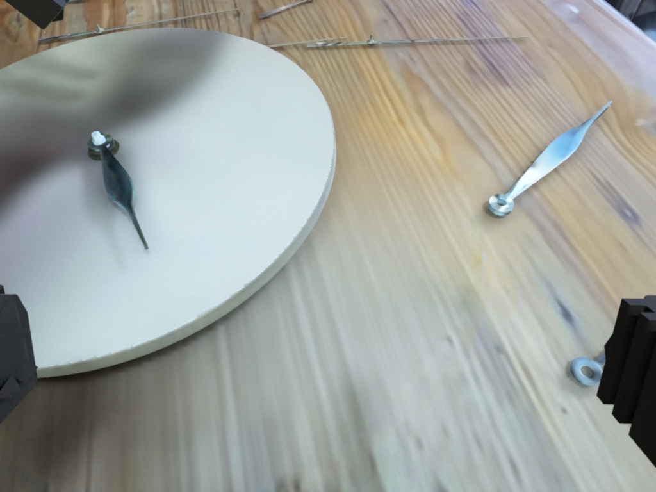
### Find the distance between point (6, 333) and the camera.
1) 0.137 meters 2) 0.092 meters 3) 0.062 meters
3

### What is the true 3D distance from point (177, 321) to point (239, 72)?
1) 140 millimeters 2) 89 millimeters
1

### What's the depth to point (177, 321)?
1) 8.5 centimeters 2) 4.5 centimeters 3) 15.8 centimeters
3

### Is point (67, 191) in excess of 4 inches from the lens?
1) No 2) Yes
2

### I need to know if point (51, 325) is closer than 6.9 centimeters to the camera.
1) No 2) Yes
1

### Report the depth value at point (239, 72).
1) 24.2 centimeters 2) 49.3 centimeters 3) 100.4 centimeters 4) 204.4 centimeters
1

